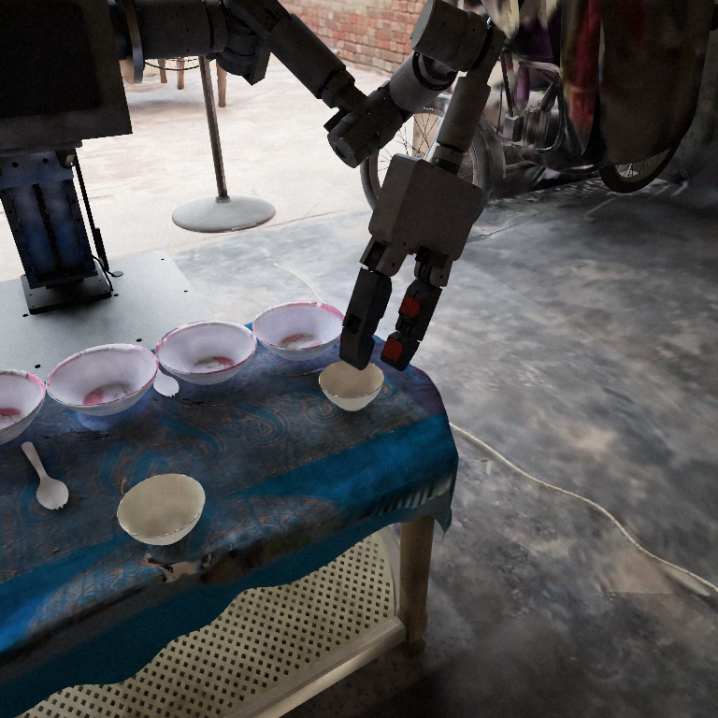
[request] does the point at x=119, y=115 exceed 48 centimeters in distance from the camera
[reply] yep
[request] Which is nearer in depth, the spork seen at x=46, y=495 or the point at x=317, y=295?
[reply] the spork seen at x=46, y=495
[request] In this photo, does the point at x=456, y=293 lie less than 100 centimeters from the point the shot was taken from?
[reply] nope
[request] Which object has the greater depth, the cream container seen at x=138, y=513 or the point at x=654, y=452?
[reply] the point at x=654, y=452
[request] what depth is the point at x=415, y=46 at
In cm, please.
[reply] 79.0 centimeters
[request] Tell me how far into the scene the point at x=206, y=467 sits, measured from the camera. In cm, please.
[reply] 82.0 centimeters
